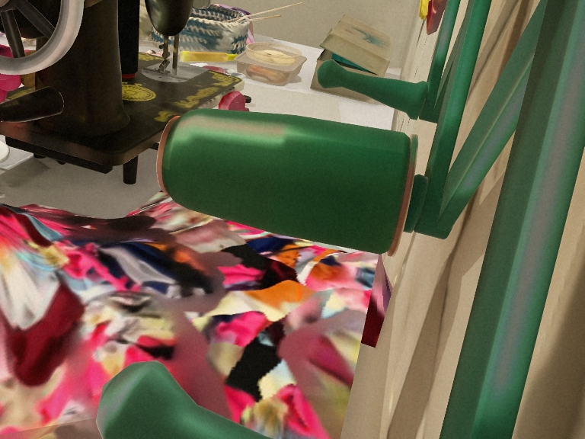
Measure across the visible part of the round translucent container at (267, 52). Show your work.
Actual size ≈ 10.9 cm
Edges: (246, 49), (299, 58)
Apparent size = sqrt((299 - 246)^2 + (58 - 49)^2) = 54 px
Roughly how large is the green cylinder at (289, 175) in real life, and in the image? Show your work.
Actual size ≈ 11.3 cm
Edges: (157, 154), (410, 196)
Apparent size = sqrt((410 - 157)^2 + (196 - 154)^2) = 256 px
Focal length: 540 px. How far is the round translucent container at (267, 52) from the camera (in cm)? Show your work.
Depth = focal length * actual size / apparent size = 540 * 10.9 / 54 = 109.0 cm
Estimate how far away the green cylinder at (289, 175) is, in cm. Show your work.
Depth = focal length * actual size / apparent size = 540 * 11.3 / 256 = 23.8 cm
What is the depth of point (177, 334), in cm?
34.9
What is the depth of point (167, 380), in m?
0.12
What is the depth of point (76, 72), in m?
0.53
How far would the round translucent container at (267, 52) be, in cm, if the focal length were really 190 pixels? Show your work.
Depth = focal length * actual size / apparent size = 190 * 10.9 / 54 = 38.4 cm
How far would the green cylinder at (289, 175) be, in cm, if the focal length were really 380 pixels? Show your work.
Depth = focal length * actual size / apparent size = 380 * 11.3 / 256 = 16.8 cm
